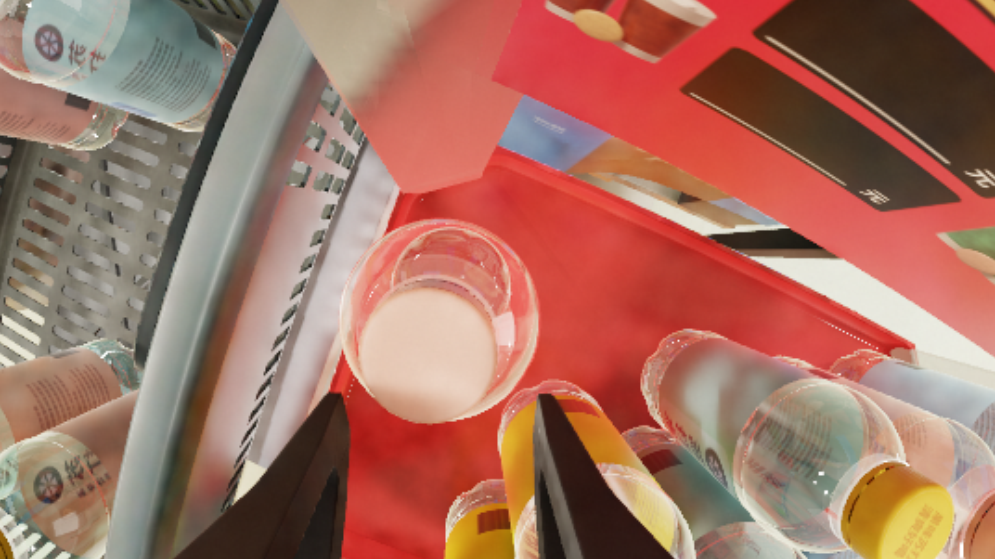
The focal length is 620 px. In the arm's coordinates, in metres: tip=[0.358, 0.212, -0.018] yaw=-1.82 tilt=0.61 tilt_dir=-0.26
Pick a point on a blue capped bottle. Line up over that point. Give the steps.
Blue capped bottle: at (73, 4)
Going straight down, the gripper lands at: (440, 408)
Gap right in the picture ≈ -0.132 m
Gap up in the picture ≈ 0.121 m
Picture right, in the arm's axes = (cos(yaw), sin(yaw)) = (cos(-1.82), sin(-1.82)) = (-0.247, -0.969)
Picture up, in the arm's axes = (-sin(yaw), cos(yaw)) = (0.969, -0.247)
Move = gap right × picture right + gap up × picture up = -0.132 × (-0.247, -0.969) + 0.121 × (0.969, -0.247) = (0.150, 0.098) m
New position = tip + move = (0.358, 0.212) + (0.150, 0.098) = (0.508, 0.310) m
Length of the move = √(0.150² + 0.098²) = 0.179 m
Lined up already (within 0.02 m)? 0.179 ≥ 0.02, so no
